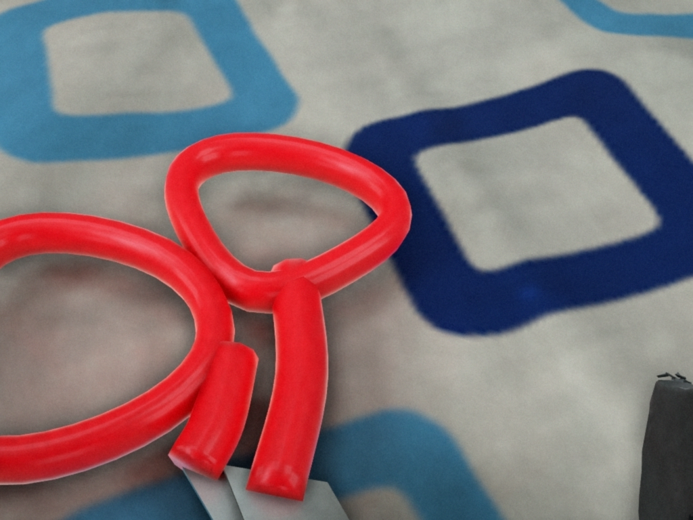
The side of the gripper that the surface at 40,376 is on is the left.
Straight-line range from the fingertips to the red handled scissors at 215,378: 0.4 in.
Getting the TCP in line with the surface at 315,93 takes 0.1 in right and 1.3 in up.
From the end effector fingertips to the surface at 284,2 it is 3.7 in.
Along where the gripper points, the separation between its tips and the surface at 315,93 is 2.5 in.
